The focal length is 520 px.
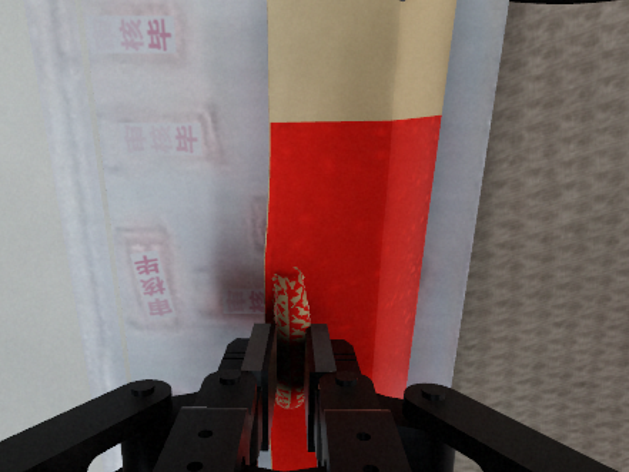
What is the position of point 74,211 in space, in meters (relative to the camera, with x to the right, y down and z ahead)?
(-0.087, -0.007, 0.185)

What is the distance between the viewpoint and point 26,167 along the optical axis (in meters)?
0.18

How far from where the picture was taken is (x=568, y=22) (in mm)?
184

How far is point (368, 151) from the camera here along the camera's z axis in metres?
0.15

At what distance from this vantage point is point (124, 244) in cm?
18.9

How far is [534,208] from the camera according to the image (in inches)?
7.86

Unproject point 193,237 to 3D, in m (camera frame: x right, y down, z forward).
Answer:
(-0.045, 0.002, 0.189)

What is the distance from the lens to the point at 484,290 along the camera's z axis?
20.8cm

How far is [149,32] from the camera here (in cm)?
17.1

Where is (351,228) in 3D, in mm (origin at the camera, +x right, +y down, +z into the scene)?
(10, -1, 157)

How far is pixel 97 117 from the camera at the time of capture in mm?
177

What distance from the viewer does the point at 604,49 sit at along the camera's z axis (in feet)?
0.61

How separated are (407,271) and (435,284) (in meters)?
0.02
